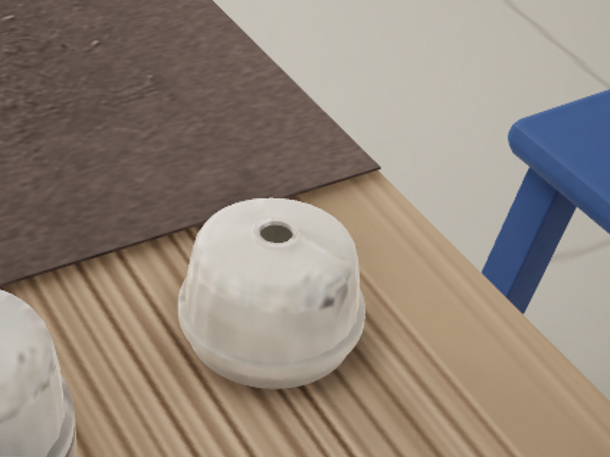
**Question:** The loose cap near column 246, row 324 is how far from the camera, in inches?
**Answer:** Approximately 14.3 inches.

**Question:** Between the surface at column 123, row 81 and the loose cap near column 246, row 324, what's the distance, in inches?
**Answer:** Approximately 5.5 inches.

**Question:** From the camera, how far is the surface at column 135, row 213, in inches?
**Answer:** Approximately 16.7 inches.

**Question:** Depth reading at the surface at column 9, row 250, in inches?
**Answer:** Approximately 16.1 inches.

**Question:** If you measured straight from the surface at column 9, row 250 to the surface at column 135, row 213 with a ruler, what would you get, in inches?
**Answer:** Approximately 1.5 inches.

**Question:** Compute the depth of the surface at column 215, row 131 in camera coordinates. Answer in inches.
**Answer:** Approximately 18.0 inches.

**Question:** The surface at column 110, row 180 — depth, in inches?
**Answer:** Approximately 17.1 inches.

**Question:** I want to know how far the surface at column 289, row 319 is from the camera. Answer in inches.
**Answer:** Approximately 14.3 inches.

